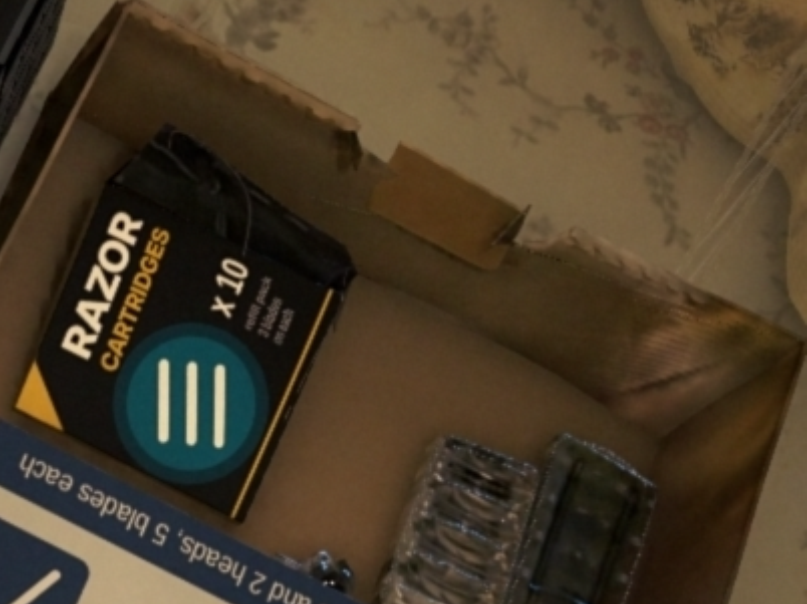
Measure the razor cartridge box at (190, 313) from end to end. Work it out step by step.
Actual size ≈ 11.4 cm
Edge pixels: (118, 463), (254, 182)
Size in pixels = √((254 - 118)² + (463 - 182)²) = 312 px
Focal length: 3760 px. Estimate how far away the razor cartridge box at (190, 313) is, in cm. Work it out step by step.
Distance = focal length × actual size / size in pixels = 3760 × 11.4 / 312 = 137.4 cm
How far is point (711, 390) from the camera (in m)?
1.418
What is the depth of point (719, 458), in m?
1.394
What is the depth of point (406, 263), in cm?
142.0
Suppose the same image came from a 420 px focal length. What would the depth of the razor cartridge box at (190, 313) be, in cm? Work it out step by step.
Distance = focal length × actual size / size in pixels = 420 × 11.4 / 312 = 15.3 cm
